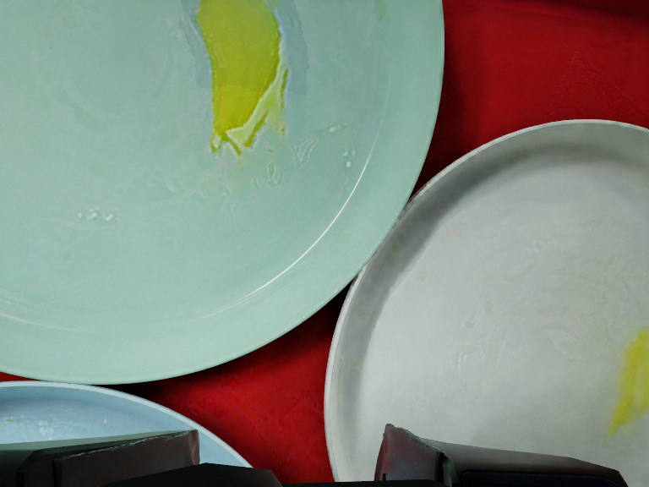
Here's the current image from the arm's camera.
Input: Is pixel (289,380) left or right of the gripper, and by how much, in centimetres?
Output: 0.4 centimetres to the left.
Input: Give the lateral move that would center the gripper on pixel (433,172). Use centimetres.
Output: 4.6 centimetres to the right.
Input: How much do the fingers need to go left or right to get in line with pixel (510,252), in centimetres?
Output: 7.6 centimetres to the right.
Input: What is the depth gap between the gripper fingertips and pixel (510,252), along the approach direction only, in centimetres?
Output: 9.2 centimetres.
Input: Along the viewing direction, how far away is pixel (433,172), in centimetres?
Output: 22.6 centimetres.
Input: up/down in my cam frame to face pixel (433,172)
Output: Up.
